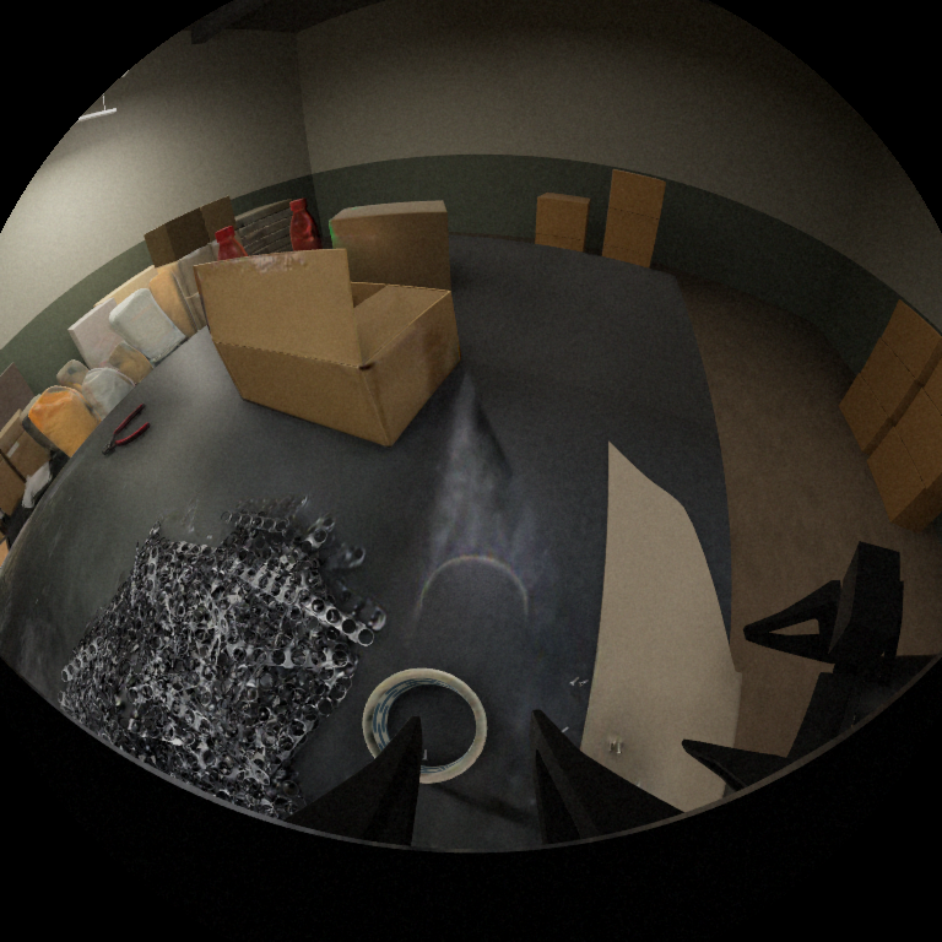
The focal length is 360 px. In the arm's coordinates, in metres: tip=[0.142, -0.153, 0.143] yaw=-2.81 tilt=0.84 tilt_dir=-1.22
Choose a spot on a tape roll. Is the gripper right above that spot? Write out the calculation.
Tape roll: pixel (390, 685)
Going straight down, the gripper lands at: (476, 724)
Offset right in the picture ~ -0.066 m
Offset up in the picture ~ 0.029 m
Picture right, in the arm's axes = (cos(yaw), sin(yaw)) = (cos(-2.81), sin(-2.81)) = (-0.946, -0.326)
Picture up, in the arm's axes = (-sin(yaw), cos(yaw)) = (0.326, -0.946)
Move = offset right * picture right + offset up * picture up = -0.066 * (-0.946, -0.326) + 0.029 * (0.326, -0.946) = (0.072, -0.006) m
Target = tip + move = (0.142, -0.153) + (0.072, -0.006) = (0.214, -0.159) m
Length of the move = sqrt(0.072**2 + (-0.006)**2) = 0.072 m
Lined up (within 0.02 m)? 0.072 >= 0.02, so no
